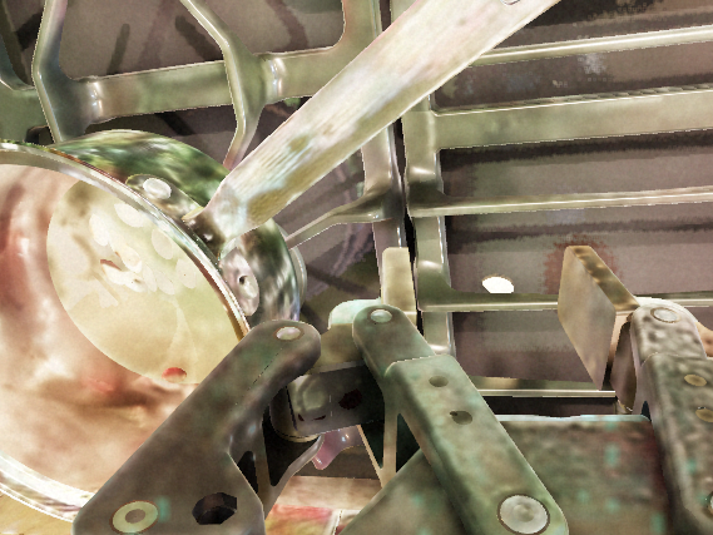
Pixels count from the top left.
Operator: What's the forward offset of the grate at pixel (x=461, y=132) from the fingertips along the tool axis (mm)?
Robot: 147 millimetres.
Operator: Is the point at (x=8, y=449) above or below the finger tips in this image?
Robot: Below.
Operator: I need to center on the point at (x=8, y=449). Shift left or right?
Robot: Left.
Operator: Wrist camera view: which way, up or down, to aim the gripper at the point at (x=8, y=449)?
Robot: Down.
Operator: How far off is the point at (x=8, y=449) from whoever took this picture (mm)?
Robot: 299 millimetres.
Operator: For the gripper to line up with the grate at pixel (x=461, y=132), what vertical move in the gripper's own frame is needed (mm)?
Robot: Up 10 millimetres.
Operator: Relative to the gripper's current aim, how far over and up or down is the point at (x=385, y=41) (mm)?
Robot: Left 27 millimetres / up 58 millimetres.
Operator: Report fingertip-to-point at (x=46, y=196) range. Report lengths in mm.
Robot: 245 millimetres.
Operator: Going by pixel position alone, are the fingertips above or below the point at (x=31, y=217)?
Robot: Below.
